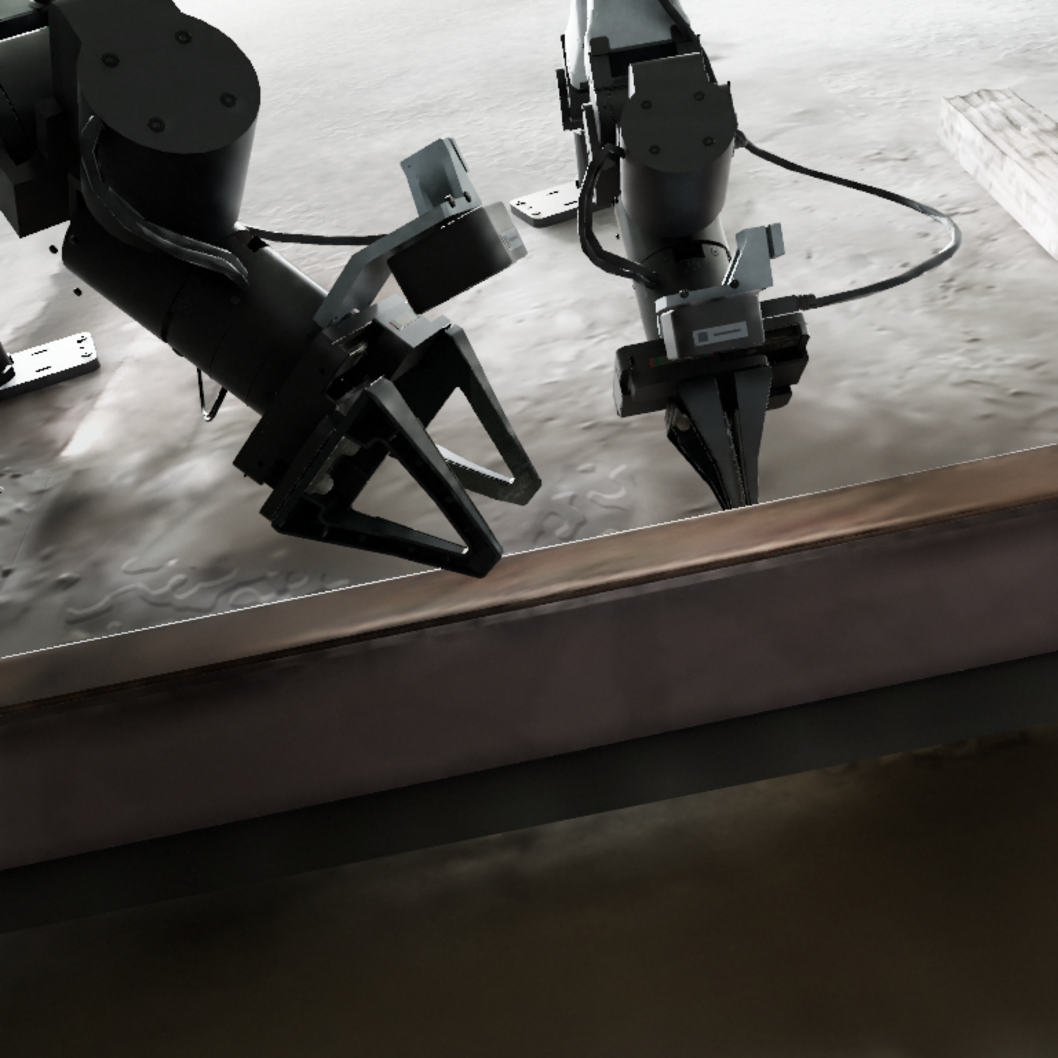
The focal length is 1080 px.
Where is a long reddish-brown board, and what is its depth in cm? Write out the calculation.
Pixel: (853, 586)
Opposite edges: (507, 555), (549, 756)
Size in pixels = √((549 − 507)² + (756 − 555)²) = 205 px
Actual size ≈ 9.5 cm
Depth = focal length × actual size ÷ size in pixels = 1080 × 9.5 ÷ 205 = 50.0 cm
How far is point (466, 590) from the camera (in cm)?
46.0
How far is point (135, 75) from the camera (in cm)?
34.5
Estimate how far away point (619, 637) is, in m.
0.456
